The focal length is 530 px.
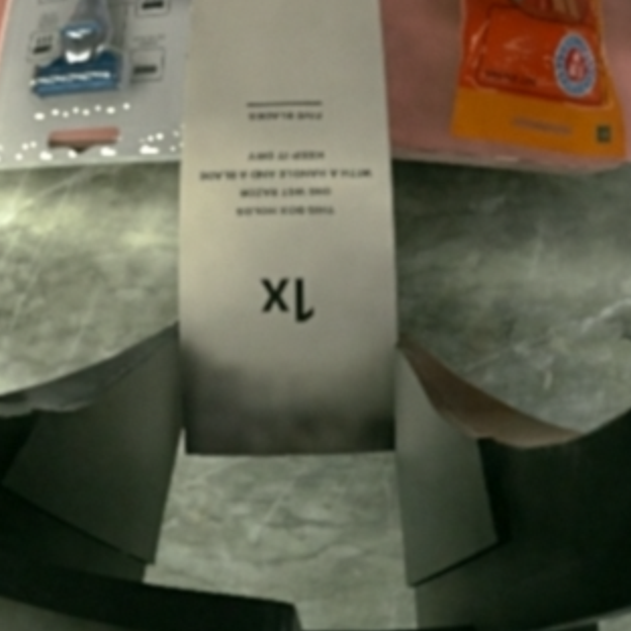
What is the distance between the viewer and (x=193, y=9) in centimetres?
13.2

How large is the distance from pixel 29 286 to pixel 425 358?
19.2 cm

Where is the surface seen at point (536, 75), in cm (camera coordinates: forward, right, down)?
(17.8, 8.7, -9.2)

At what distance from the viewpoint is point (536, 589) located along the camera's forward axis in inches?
1.89

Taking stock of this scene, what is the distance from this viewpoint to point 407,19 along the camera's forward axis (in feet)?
0.629

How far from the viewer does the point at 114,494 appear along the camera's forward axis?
9.2cm

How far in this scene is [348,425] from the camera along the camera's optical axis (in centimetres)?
13.3

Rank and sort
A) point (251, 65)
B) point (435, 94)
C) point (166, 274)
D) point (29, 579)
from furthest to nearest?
point (166, 274) → point (435, 94) → point (251, 65) → point (29, 579)

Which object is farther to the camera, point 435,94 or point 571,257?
point 571,257

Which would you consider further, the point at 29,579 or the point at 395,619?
the point at 395,619

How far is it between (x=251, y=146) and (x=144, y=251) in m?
0.108

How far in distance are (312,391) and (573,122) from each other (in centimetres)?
14.9

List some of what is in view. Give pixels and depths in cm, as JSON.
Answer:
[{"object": "orange razor pack", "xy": [553, 79], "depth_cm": 17.8}]

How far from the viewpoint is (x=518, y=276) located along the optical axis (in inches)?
8.82

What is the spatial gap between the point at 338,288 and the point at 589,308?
154mm

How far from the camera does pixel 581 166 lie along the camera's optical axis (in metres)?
0.196

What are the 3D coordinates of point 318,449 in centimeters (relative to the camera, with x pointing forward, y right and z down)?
(13.3, 0.1, 3.5)

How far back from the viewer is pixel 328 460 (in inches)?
8.99
